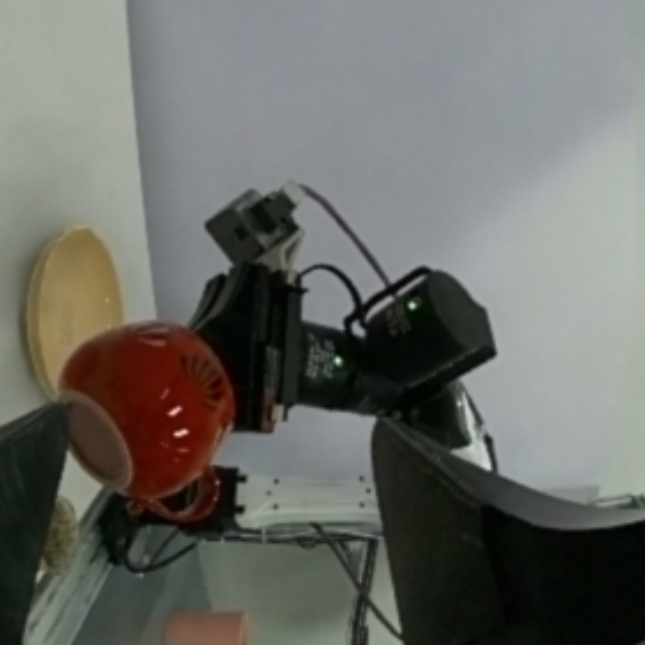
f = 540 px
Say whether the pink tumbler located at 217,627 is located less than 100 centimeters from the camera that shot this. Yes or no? Yes.
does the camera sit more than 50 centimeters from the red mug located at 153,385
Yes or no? No.
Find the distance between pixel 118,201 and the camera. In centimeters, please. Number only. 67.9
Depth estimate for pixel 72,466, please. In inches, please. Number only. 20.3
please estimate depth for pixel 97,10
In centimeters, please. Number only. 58.9
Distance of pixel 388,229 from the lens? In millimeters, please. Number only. 852
